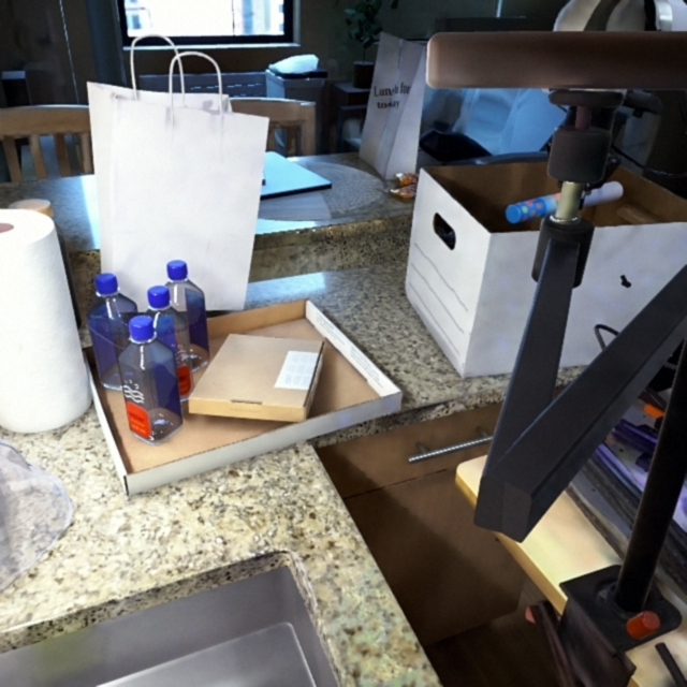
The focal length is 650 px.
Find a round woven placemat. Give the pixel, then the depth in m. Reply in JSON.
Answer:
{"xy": [334, 203], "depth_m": 1.397}

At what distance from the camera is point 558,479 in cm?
22.7

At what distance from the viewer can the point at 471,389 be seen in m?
1.033

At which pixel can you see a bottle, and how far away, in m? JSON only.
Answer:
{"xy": [146, 403], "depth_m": 0.847}

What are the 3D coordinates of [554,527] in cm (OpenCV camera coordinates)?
(23.2, 20.2, 71.2)

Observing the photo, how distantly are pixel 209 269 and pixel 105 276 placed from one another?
0.699 feet

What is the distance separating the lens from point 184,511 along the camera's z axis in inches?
31.26

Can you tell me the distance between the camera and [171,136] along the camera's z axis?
0.977 metres

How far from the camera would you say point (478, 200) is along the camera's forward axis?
4.054ft

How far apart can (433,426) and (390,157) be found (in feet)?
2.409

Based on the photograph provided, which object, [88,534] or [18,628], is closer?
[18,628]

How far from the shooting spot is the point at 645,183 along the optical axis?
3.779ft

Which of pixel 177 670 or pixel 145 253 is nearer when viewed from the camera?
pixel 177 670

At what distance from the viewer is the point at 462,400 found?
1.019 metres

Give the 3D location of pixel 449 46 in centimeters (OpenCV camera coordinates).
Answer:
(5.7, -16.0, 35.0)

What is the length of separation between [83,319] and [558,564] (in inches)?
35.68

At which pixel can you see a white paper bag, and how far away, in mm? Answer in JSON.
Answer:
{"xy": [207, 194], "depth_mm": 1040}

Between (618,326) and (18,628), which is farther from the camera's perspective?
(618,326)

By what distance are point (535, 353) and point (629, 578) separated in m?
0.410

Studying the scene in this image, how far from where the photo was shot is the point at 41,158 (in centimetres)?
174.2

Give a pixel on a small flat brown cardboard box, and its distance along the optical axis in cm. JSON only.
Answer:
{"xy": [293, 369], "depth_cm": 98.4}
